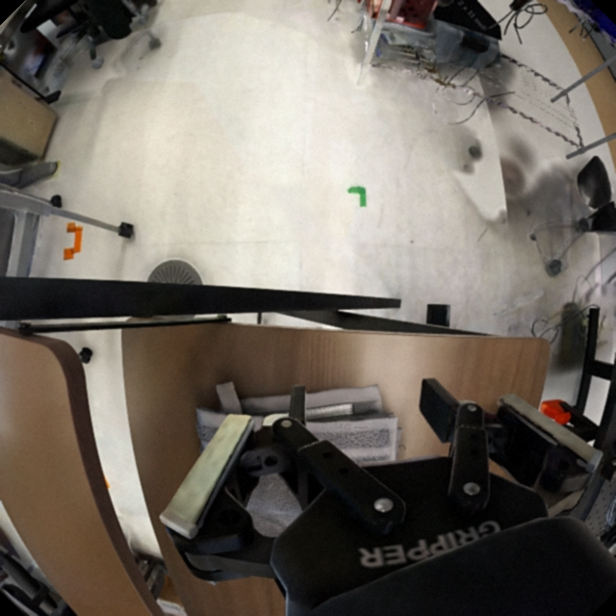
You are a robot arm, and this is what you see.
is the spot at pixel (173, 420) further away than 400 millimeters from cam
(yes/no) No.
is the spot at pixel (350, 373) further away than 100 millimeters from cam
(yes/no) Yes.
is the spot at pixel (171, 427) further away than 100 millimeters from cam
(yes/no) Yes.
